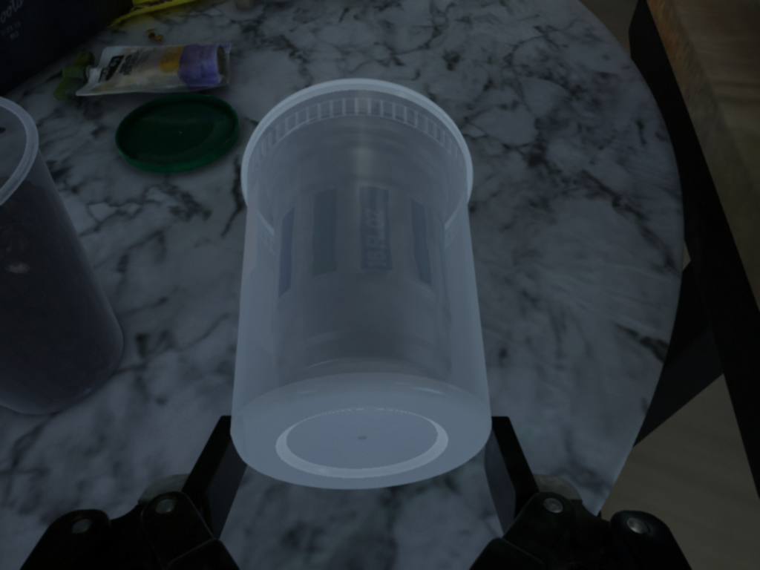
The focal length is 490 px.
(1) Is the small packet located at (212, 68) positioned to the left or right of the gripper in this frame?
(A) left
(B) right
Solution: (A)
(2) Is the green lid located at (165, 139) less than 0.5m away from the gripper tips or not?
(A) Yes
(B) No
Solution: (A)
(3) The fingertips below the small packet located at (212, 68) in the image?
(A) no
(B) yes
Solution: (B)
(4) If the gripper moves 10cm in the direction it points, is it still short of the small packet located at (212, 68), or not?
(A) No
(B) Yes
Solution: (B)
